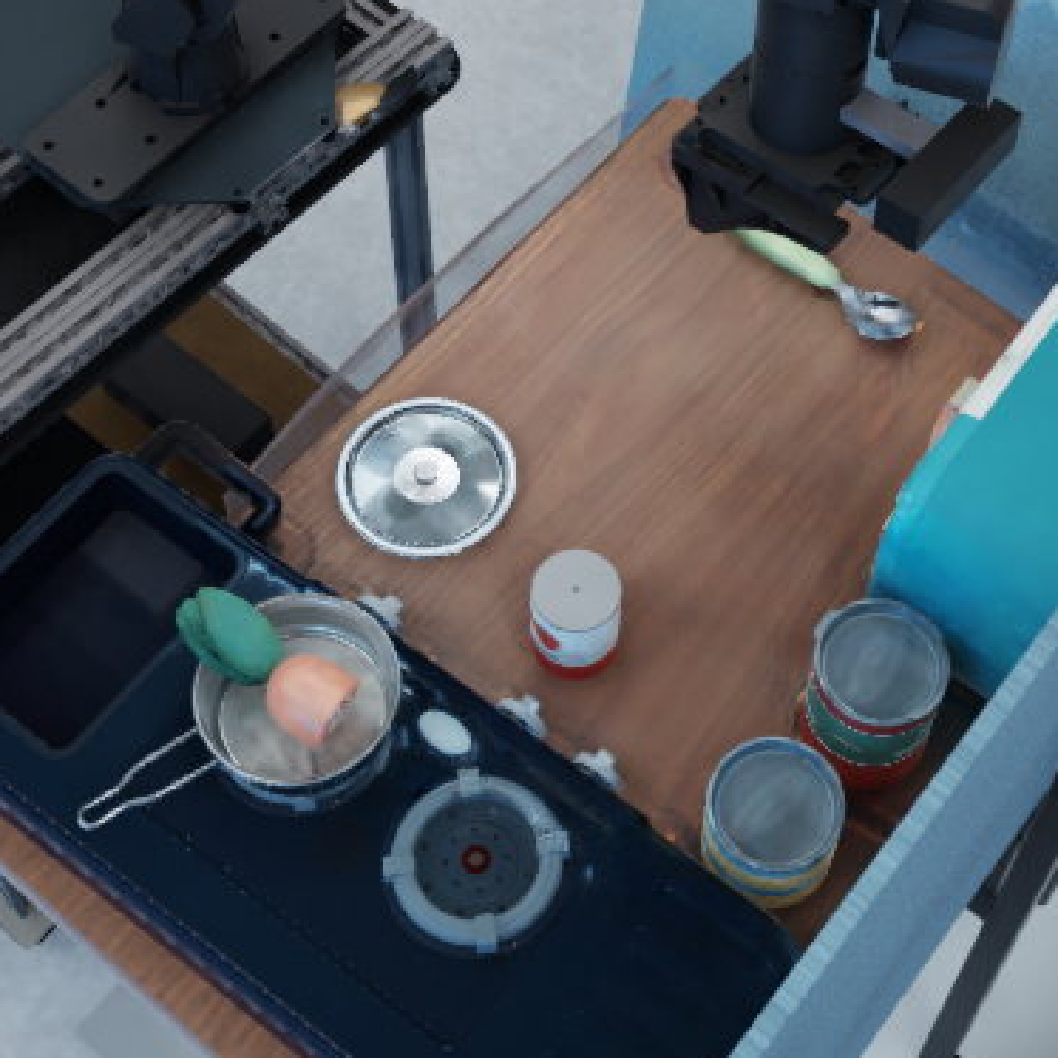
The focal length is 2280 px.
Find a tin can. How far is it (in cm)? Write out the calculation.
Location: (798, 812)
Edge pixels: (706, 799), (836, 843)
Size in pixels = √((836 - 706)² + (843 - 799)²) = 137 px
True size ≈ 6.5 cm
Distance from the camera = focal length · true size / size in pixels = 2280 · 6.5 / 137 = 108.2 cm
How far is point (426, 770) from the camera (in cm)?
110.2
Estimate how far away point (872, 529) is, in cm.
123.8
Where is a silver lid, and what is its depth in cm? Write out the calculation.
Location: (443, 475)
Edge pixels: (334, 477), (519, 477)
Size in pixels = 519 - 334 = 185 px
True size ≈ 9.9 cm
Distance from the camera = focal length · true size / size in pixels = 2280 · 9.9 / 185 = 122.0 cm
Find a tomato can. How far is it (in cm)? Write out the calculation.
Location: (849, 702)
Edge pixels: (808, 682), (938, 705)
Size in pixels = √((938 - 808)² + (705 - 682)²) = 132 px
True size ≈ 6.4 cm
Distance from the camera = focal length · true size / size in pixels = 2280 · 6.4 / 132 = 110.5 cm
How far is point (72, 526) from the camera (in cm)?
118.1
